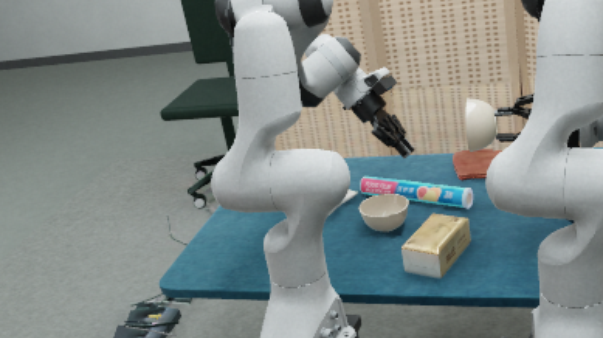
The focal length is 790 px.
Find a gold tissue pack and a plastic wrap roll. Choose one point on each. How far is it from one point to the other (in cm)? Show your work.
Gold tissue pack: pixel (439, 230), depth ≈ 172.3 cm
Plastic wrap roll: pixel (434, 191), depth ≈ 196.2 cm
Gap in the image plane ≈ 8.5 cm
Depth gap = 196.2 − 172.3 = 23.9 cm
Total distance = √(gap in the image plane² + depth gap²) = √(8.5² + 23.9²) = 25.4 cm
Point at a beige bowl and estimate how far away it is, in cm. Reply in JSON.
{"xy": [382, 219], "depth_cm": 185.4}
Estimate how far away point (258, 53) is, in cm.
133.1
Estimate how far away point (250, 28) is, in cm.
133.2
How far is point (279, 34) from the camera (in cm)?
134.1
